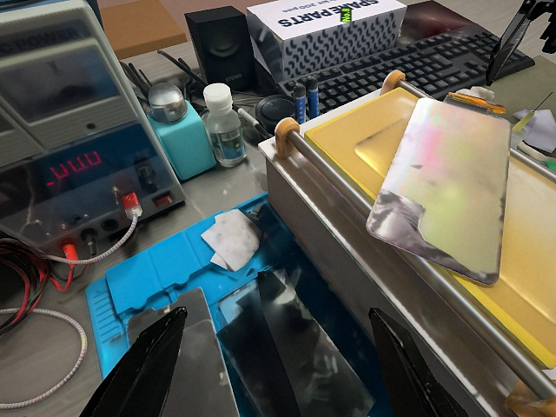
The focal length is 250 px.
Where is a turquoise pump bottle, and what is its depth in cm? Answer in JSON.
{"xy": [185, 141], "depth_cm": 29.2}
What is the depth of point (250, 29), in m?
0.39
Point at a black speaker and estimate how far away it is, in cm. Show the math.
Position in the image: (222, 65)
Edges: (196, 57), (251, 44)
Size in pixels = sqrt((251 - 196)^2 + (57 - 44)^2) = 57 px
Real size ≈ 9.1 cm
Depth = focal length * real size / size in pixels = 250 * 9.1 / 57 = 39.9 cm
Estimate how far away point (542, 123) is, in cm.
37.6
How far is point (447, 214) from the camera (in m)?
0.16
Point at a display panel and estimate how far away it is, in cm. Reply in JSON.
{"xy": [433, 188], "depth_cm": 17.0}
